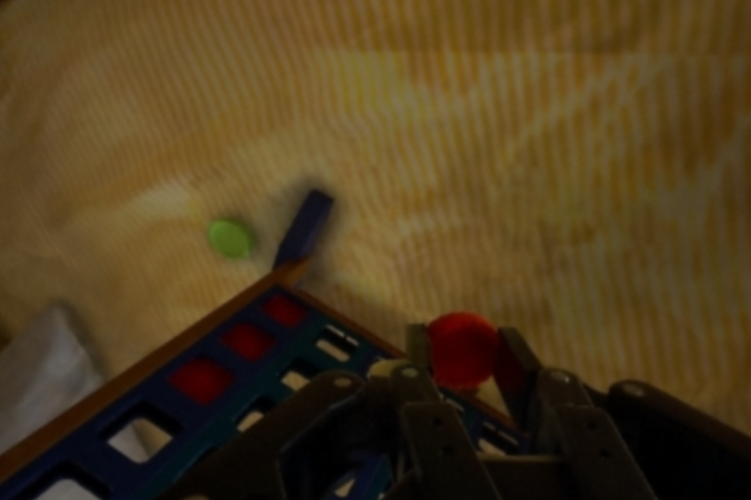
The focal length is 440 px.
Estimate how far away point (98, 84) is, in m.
0.29
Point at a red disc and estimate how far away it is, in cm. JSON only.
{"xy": [467, 350], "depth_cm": 16.8}
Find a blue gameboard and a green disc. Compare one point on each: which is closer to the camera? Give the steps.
Blue gameboard: at (89, 451), depth ≈ 15.5 cm
Green disc: at (243, 244), depth ≈ 30.5 cm
Compare the depths: 15.5 < 30.5
Closer: blue gameboard
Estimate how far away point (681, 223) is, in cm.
21.5
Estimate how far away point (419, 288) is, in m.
0.29
